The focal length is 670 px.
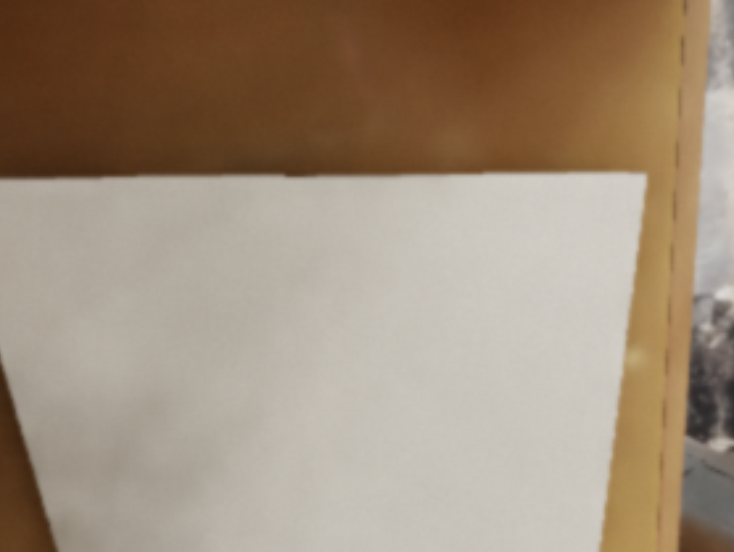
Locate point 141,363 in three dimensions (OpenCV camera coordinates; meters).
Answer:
(-0.051, 0.020, 0.146)

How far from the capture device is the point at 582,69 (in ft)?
0.46

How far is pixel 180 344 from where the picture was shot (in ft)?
0.48

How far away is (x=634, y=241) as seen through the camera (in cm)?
14.8

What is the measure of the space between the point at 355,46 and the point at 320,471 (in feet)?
0.31

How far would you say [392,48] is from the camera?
0.14 metres

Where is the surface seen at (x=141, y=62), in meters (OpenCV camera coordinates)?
(-0.047, -0.043, 0.134)

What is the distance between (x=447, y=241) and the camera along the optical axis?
5.68 inches

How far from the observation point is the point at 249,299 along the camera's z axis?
14.4cm

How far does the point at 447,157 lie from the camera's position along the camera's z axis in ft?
0.47

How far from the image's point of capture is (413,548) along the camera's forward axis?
0.16 m

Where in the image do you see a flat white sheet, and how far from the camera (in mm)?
(339, 320), 147 mm
